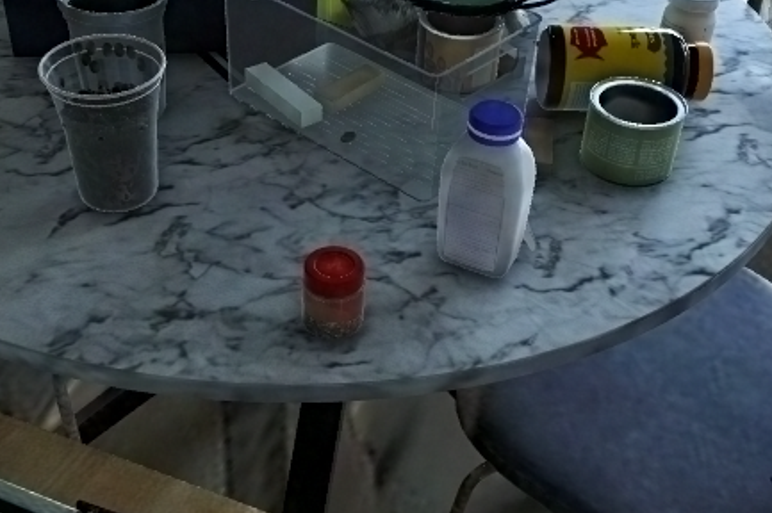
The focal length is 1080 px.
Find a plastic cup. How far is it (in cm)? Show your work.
Position in the image: (132, 180)
Edge pixels: (101, 33), (101, 211)
Span in pixels = 211 − 33 = 178 px
Actual span ≈ 14.4 cm
Depth = focal length × actual span ÷ span in pixels = 1080 × 14.4 ÷ 178 = 87.4 cm
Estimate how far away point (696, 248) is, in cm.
89.4
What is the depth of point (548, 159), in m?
0.958
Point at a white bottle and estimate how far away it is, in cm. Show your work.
Position in the image: (476, 182)
Edge pixels: (438, 198), (529, 210)
Span in pixels = √((529 − 438)² + (210 − 198)²) = 92 px
Actual span ≈ 6.9 cm
Depth = focal length × actual span ÷ span in pixels = 1080 × 6.9 ÷ 92 = 81.0 cm
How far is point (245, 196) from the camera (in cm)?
91.7
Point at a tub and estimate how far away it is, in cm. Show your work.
Position in the image: (640, 118)
Edge pixels: (586, 120), (677, 143)
Span in pixels = √((677 − 586)² + (143 − 120)²) = 94 px
Actual span ≈ 8.0 cm
Depth = focal length × actual span ÷ span in pixels = 1080 × 8.0 ÷ 94 = 91.9 cm
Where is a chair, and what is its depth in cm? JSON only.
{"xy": [719, 449], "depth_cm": 115.7}
